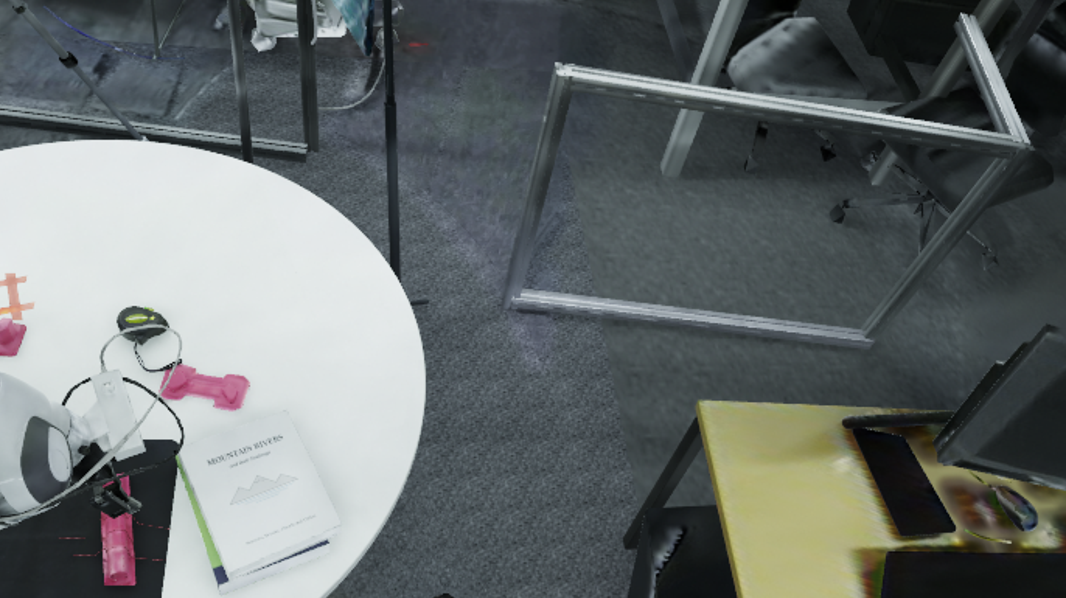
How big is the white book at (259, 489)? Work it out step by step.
Physical size ≈ 23.7 cm
Endpoints: (234, 428), (287, 556)
Size in the image = √((287 - 234)² + (556 - 428)²) = 139 px
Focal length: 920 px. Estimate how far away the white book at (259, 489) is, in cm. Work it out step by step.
Depth = focal length × physical size / size in the image = 920 × 23.7 / 139 = 156.9 cm
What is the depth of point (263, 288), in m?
1.82
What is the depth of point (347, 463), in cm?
163.4
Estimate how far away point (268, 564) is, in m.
1.45
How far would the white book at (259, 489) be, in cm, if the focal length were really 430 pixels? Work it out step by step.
Depth = focal length × physical size / size in the image = 430 × 23.7 / 139 = 73.3 cm
